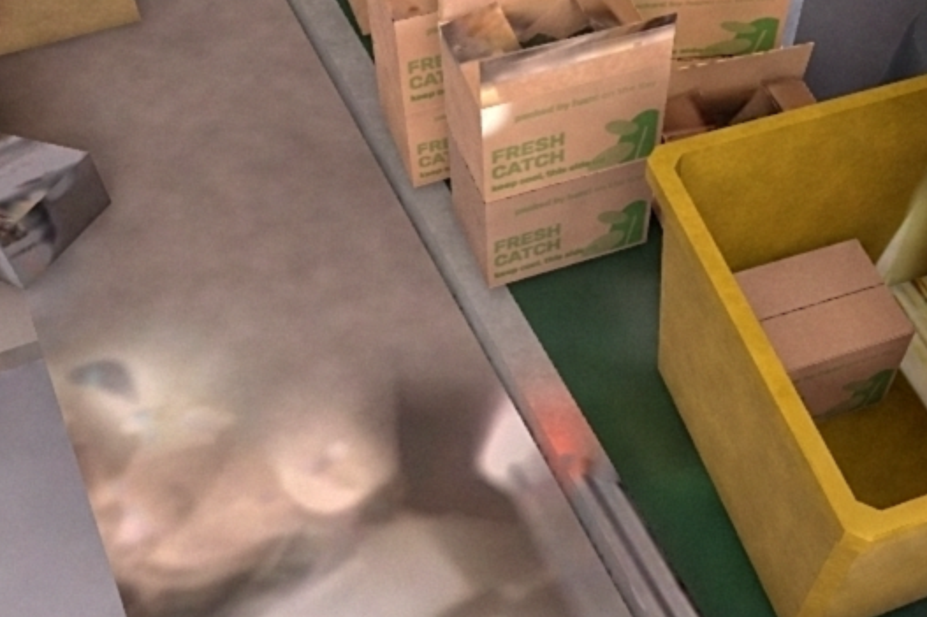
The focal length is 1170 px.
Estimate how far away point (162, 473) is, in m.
1.091
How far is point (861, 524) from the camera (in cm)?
74.8
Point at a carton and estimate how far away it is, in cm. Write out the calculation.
Pixel: (593, 81)
Endpoints: (445, 93), (671, 46)
Apparent size = sqrt((671 - 445)^2 + (93 - 46)^2) = 231 px
True size ≈ 21.4 cm
Distance = focal length * true size / apparent size = 1170 * 21.4 / 231 = 108.4 cm
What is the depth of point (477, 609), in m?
1.035
